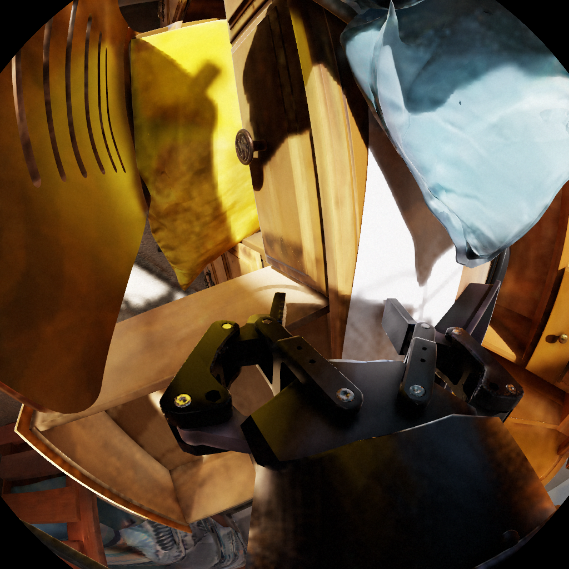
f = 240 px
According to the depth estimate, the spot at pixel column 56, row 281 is 8.9 centimeters from the camera.
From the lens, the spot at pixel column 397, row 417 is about 6.4 centimeters away.
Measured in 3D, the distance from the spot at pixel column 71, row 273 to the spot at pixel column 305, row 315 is 18.4 centimeters.
